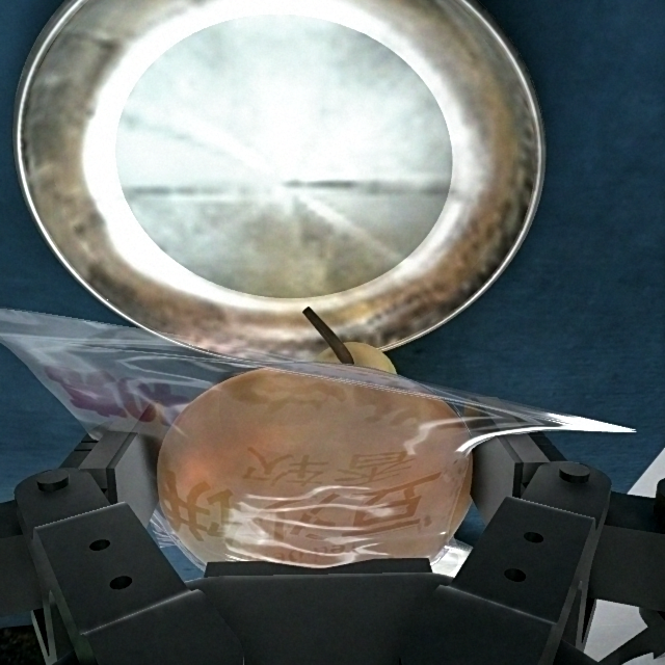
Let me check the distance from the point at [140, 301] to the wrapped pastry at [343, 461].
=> My estimate is 10.6 cm.
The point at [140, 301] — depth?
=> Around 20.5 cm.
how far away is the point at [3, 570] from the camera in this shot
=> It's roughly 10.0 cm from the lens.
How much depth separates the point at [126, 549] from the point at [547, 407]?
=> Looks like 19.6 cm.
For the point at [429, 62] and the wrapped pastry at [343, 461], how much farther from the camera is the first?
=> 2.5 cm.
